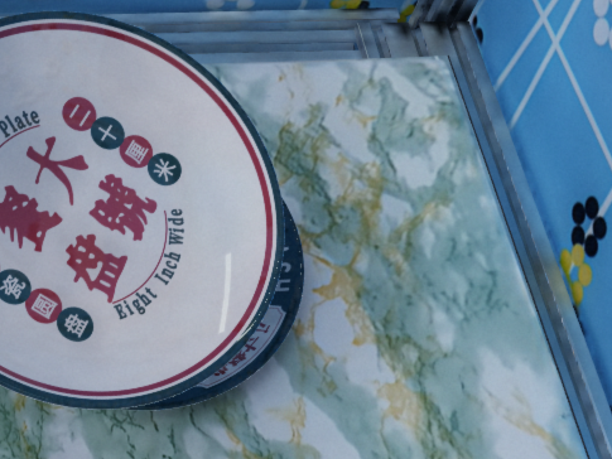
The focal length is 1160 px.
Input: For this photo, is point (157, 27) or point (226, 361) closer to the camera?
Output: point (226, 361)
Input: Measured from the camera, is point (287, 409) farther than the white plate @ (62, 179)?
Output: yes
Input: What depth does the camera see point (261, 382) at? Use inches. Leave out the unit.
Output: 26.1
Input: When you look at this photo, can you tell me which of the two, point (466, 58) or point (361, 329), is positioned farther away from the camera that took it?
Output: point (466, 58)
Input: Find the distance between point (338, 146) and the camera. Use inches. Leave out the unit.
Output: 30.2
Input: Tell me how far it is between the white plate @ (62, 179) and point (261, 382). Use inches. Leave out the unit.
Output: 7.1
